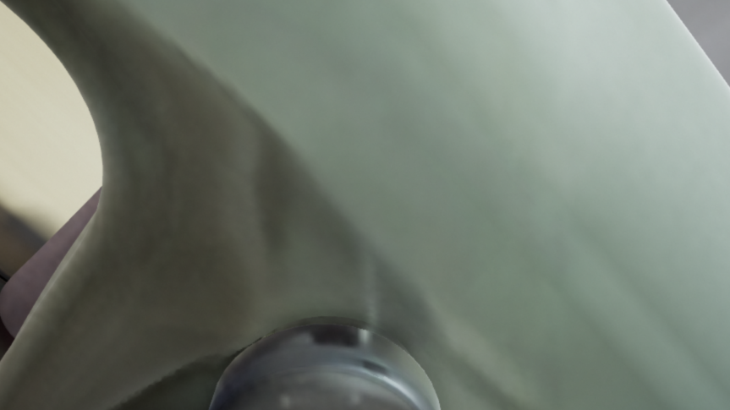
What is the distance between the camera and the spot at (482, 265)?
112 millimeters

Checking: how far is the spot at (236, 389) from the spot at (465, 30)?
60 millimeters

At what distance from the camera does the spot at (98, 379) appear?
124 millimeters

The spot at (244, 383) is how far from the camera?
105 millimeters

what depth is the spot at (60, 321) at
125 millimeters

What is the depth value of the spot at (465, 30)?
98 millimeters

